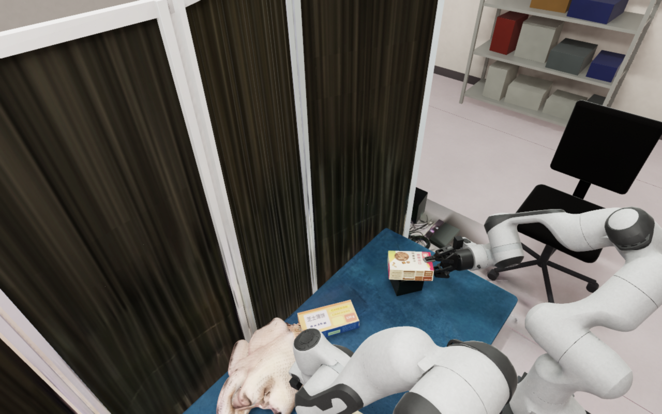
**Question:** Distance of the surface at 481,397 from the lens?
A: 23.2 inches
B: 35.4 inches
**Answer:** A

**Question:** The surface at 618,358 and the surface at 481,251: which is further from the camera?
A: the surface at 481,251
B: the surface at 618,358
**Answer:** A

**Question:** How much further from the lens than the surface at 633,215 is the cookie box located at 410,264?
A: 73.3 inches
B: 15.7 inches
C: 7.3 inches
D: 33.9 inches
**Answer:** B

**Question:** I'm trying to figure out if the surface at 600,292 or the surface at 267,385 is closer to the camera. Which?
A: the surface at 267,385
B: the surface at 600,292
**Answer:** B

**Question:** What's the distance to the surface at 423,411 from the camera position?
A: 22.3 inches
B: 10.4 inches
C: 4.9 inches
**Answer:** A

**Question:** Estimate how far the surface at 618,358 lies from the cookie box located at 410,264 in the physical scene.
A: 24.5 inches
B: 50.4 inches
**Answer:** A

